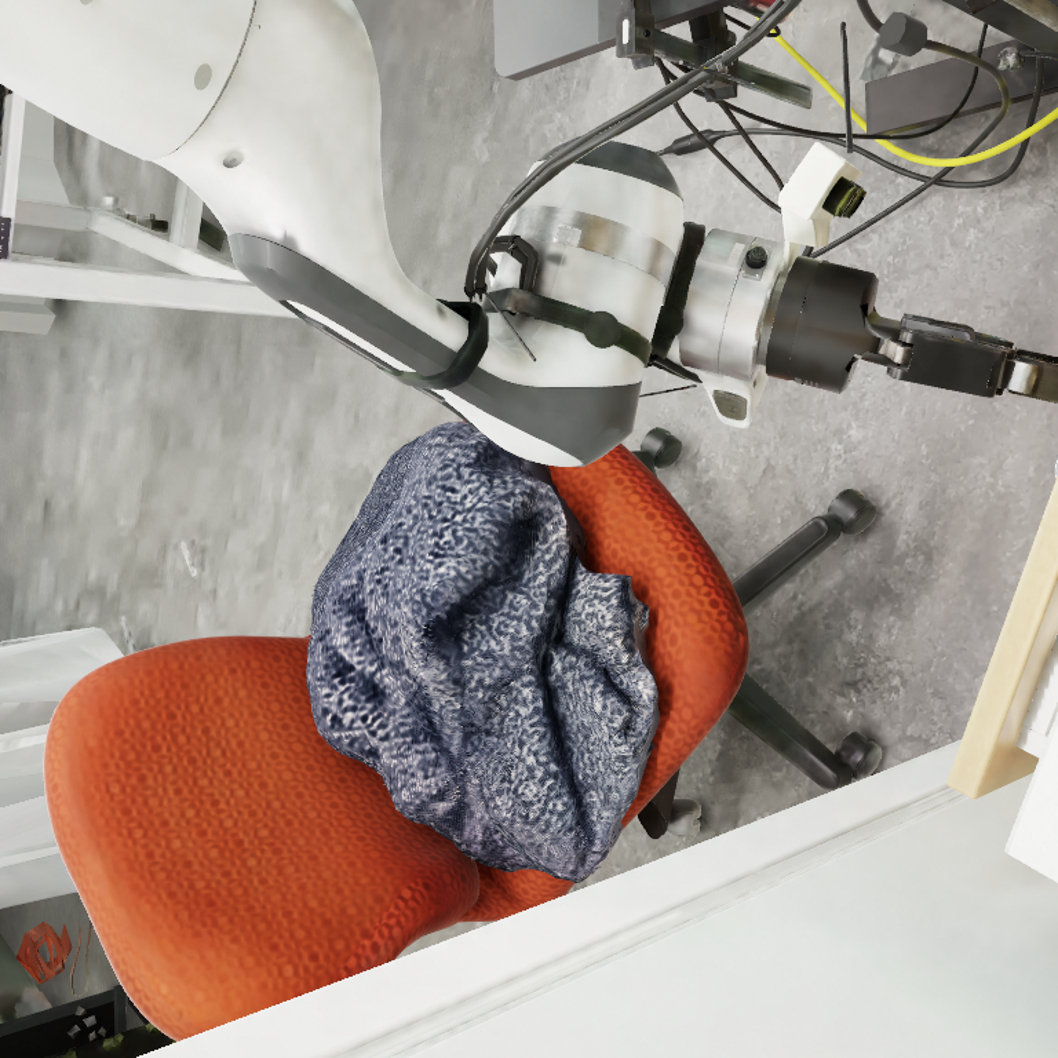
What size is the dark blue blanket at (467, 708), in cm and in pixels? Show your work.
True span ≈ 39.5 cm
Endpoints: (406, 817), (576, 518)
Span in the image = √((576 − 406)² + (817 − 518)²) = 344 px
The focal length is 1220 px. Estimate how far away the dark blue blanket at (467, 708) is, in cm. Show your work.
Depth = focal length × true span ÷ span in the image = 1220 × 39.5 ÷ 344 = 140.1 cm
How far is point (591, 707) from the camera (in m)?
1.323
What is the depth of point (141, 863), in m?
1.324
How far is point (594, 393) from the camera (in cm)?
65.9
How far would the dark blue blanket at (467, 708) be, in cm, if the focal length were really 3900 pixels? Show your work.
Depth = focal length × true span ÷ span in the image = 3900 × 39.5 ÷ 344 = 447.8 cm
